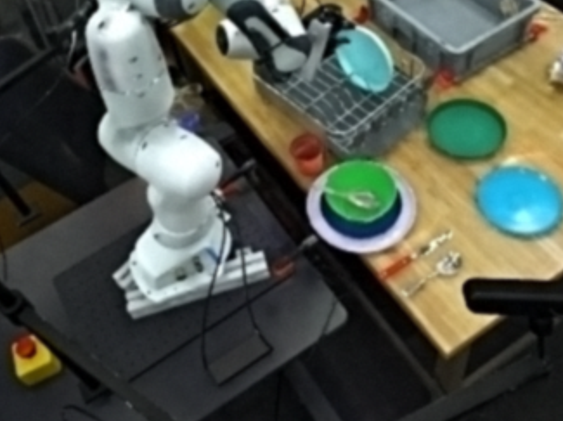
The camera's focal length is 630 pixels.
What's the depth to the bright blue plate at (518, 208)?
I'd estimate 4.8 ft.
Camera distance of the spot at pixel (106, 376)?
About 2.9 ft.
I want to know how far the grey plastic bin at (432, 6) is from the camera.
It's 6.0 ft away.
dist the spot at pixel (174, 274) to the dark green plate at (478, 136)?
Estimated: 2.7 ft.
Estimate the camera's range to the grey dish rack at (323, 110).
Close to 5.4 ft.
